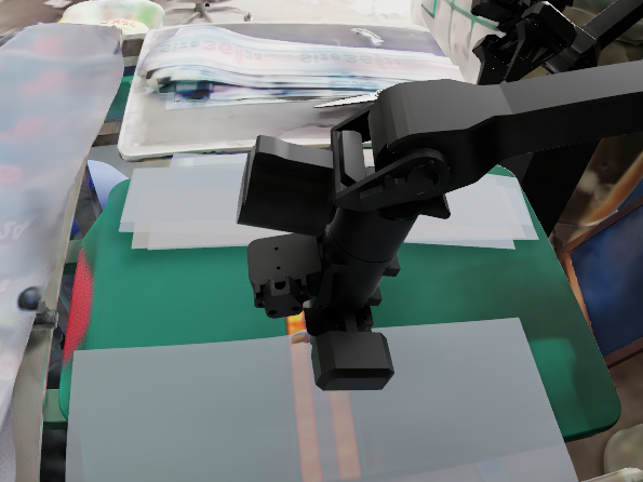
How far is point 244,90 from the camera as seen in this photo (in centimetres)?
81.0

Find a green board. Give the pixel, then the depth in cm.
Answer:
[566,348], 54.4 cm

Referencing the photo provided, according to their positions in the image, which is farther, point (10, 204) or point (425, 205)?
point (10, 204)

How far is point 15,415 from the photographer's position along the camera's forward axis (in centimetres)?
46.1

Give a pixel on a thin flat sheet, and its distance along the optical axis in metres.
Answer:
(150, 202), 0.622 metres

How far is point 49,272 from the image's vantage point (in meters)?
0.522

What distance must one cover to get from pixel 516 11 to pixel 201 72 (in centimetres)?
47.5

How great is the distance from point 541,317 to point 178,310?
40.3 centimetres

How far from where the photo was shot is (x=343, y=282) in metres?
0.417

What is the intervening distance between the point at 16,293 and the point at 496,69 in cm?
65.4

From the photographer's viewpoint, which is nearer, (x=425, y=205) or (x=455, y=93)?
(x=455, y=93)

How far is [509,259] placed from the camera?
624 mm

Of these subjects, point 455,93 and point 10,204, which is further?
point 10,204

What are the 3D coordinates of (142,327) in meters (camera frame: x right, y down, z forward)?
(-0.186, 0.087, 0.523)

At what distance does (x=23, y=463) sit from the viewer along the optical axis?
1.410 feet

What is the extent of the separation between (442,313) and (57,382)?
2.594 feet

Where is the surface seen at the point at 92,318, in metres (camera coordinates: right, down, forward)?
(-0.243, 0.078, 0.526)

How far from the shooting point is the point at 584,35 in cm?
71.8

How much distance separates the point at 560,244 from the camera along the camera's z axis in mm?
1709
